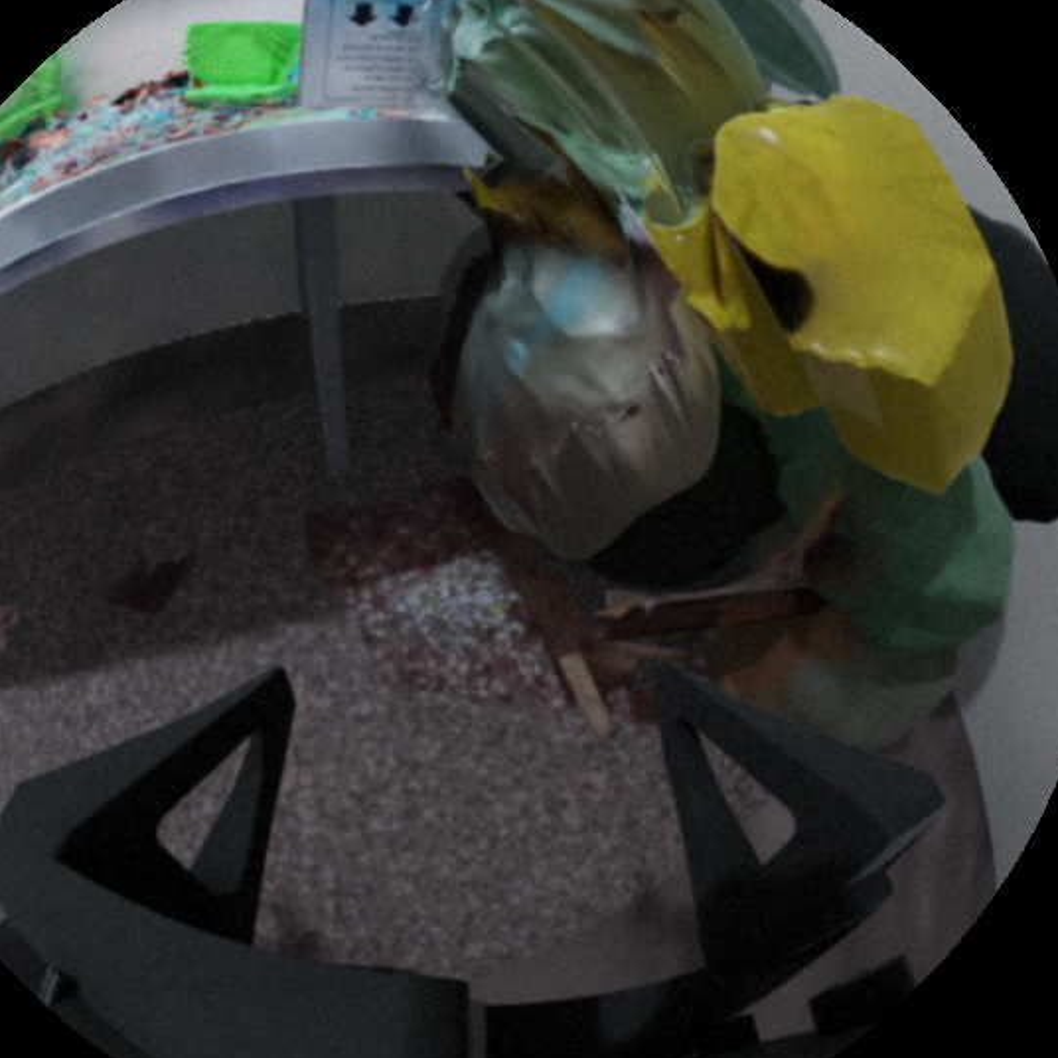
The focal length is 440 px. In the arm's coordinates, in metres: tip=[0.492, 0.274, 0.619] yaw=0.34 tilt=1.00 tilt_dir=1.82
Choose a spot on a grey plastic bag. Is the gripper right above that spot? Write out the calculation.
Grey plastic bag: pixel (591, 350)
Going straight down, the gripper lands at: (415, 765)
Gap right in the picture ≈ 0.124 m
Gap up in the picture ≈ 0.311 m
Picture right, in the arm's axes = (cos(yaw), sin(yaw)) = (cos(0.34), sin(0.34)) = (0.943, 0.333)
Picture up, in the arm's axes = (-sin(yaw), cos(yaw)) = (-0.333, 0.943)
Move = gap right × picture right + gap up × picture up = 0.124 × (0.943, 0.333) + 0.311 × (-0.333, 0.943) = (0.013, 0.335) m
Goal = tip + move = (0.492, 0.274) + (0.013, 0.335) = (0.505, 0.609) m
Length of the move = √(0.013² + 0.335²) = 0.335 m
Lined up (within 0.02 m)? 0.335 ≥ 0.02, so no
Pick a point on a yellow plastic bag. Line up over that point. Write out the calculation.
Yellow plastic bag: pixel (786, 263)
Going straight down, the gripper lands at: (415, 765)
Gap right in the picture ≈ 0.195 m
Gap up in the picture ≈ 0.226 m
Picture right, in the arm's axes = (cos(yaw), sin(yaw)) = (cos(0.34), sin(0.34)) = (0.943, 0.333)
Picture up, in the arm's axes = (-sin(yaw), cos(yaw)) = (-0.333, 0.943)
Move = gap right × picture right + gap up × picture up = 0.195 × (0.943, 0.333) + 0.226 × (-0.333, 0.943) = (0.109, 0.278) m
Goal = tip + move = (0.492, 0.274) + (0.109, 0.278) = (0.601, 0.552) m
Length of the move = √(0.109² + 0.278²) = 0.299 m
Lined up to begin with (within 0.02 m)? 0.299 ≥ 0.02, so no
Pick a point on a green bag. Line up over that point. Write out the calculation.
Green bag: pixel (630, 180)
Going straight down, the gripper lands at: (415, 765)
Gap right in the picture ≈ 0.121 m
Gap up in the picture ≈ 0.354 m
Picture right, in the arm's axes = (cos(yaw), sin(yaw)) = (cos(0.34), sin(0.34)) = (0.943, 0.333)
Picture up, in the arm's axes = (-sin(yaw), cos(yaw)) = (-0.333, 0.943)
Move = gap right × picture right + gap up × picture up = 0.121 × (0.943, 0.333) + 0.354 × (-0.333, 0.943) = (-0.004, 0.374) m
Goal = tip + move = (0.492, 0.274) + (-0.004, 0.374) = (0.488, 0.648) m
Length of the move = √((-0.004)² + 0.374²) = 0.374 m
Lined up to begin with (within 0.02 m)? 0.374 ≥ 0.02, so no
